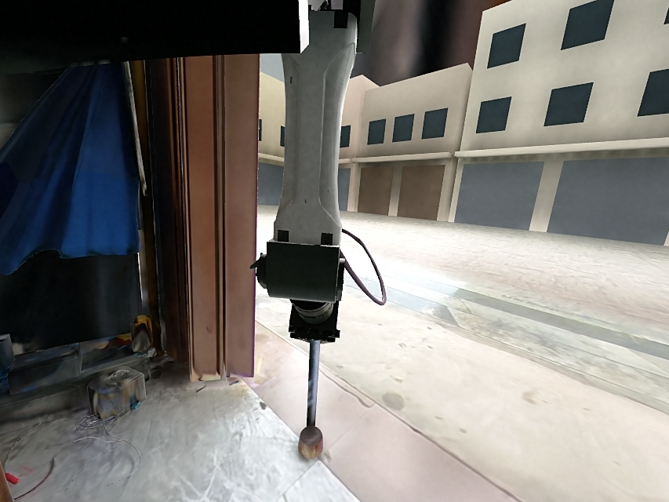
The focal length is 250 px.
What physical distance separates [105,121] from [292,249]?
637mm

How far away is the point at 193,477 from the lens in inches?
18.60

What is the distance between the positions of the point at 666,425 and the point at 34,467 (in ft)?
5.688

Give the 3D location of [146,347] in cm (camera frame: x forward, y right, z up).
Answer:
(69.4, -52.8, -27.0)

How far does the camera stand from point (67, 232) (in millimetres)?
481

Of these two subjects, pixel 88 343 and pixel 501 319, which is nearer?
pixel 88 343

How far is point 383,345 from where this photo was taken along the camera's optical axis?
106.7cm

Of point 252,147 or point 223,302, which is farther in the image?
point 223,302

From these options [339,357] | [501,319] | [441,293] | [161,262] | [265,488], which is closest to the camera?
[265,488]

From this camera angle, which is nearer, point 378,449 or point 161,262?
point 378,449

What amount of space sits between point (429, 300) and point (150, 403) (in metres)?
1.831

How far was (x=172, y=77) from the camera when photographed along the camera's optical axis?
1.897 ft

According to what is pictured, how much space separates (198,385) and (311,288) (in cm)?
67.2

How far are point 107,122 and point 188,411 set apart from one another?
69.7cm

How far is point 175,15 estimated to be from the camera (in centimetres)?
1.6

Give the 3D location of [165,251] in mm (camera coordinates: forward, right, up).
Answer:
(677, -460, -3)

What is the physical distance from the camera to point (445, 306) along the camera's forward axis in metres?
1.903

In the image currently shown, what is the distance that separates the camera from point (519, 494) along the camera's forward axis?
1.669 ft

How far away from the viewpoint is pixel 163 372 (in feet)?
2.381

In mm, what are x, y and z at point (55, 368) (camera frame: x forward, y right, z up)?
(569, -648, -273)

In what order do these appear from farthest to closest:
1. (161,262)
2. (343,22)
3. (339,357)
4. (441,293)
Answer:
(441,293) > (339,357) > (161,262) > (343,22)

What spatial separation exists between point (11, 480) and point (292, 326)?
1.923 feet

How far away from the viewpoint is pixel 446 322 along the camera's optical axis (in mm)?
1582
